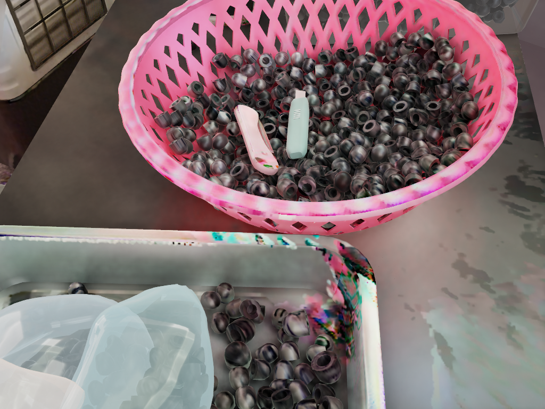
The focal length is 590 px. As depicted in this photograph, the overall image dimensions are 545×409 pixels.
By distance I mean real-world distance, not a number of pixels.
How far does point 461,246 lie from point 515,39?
12.03 inches

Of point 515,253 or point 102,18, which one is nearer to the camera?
point 515,253

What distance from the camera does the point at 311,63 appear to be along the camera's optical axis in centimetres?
58.1

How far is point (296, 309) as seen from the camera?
434mm

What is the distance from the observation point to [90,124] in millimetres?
591

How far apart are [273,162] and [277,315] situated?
128 mm

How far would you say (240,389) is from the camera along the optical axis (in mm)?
376

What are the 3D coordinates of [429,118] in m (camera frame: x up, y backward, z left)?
(0.073, -0.495, -0.132)

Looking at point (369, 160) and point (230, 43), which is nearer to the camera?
point (369, 160)

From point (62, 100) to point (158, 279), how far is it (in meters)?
0.27

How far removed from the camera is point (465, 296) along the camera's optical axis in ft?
1.43

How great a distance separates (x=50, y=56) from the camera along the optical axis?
1325 millimetres

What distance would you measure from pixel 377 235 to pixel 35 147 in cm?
34.0

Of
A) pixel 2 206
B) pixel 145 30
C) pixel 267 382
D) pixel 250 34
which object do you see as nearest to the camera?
pixel 267 382

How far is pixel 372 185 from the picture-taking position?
1.404ft

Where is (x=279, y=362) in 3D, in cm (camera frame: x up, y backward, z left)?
(-10.6, -39.1, -0.5)

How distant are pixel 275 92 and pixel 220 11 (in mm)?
93

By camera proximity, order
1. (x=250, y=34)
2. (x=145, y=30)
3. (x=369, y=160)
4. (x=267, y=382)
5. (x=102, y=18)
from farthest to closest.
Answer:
1. (x=102, y=18)
2. (x=145, y=30)
3. (x=250, y=34)
4. (x=369, y=160)
5. (x=267, y=382)

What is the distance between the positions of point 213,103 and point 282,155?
3.46 inches

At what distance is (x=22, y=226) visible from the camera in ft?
1.44

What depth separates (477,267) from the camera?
0.45m

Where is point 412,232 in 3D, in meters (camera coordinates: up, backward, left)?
(-0.023, -0.478, -0.114)
